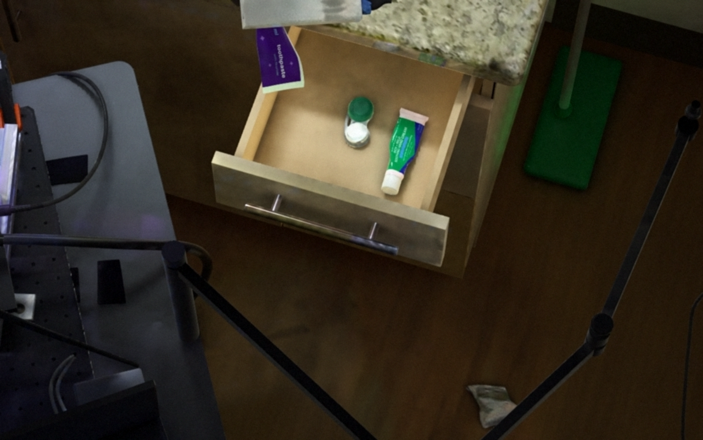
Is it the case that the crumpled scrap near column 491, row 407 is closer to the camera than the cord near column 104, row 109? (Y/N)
N
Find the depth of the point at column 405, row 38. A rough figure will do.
I'd estimate 2.4 m.
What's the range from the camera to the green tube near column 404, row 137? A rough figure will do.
Approximately 2.5 m.
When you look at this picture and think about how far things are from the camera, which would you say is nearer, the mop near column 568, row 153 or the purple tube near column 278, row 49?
That's the purple tube.
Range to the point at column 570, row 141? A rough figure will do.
I'd say 3.2 m.
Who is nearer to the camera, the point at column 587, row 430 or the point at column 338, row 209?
The point at column 338, row 209 is the nearer one.
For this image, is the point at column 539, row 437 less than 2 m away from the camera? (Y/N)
N
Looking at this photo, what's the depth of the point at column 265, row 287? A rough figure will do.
3.1 m, roughly.
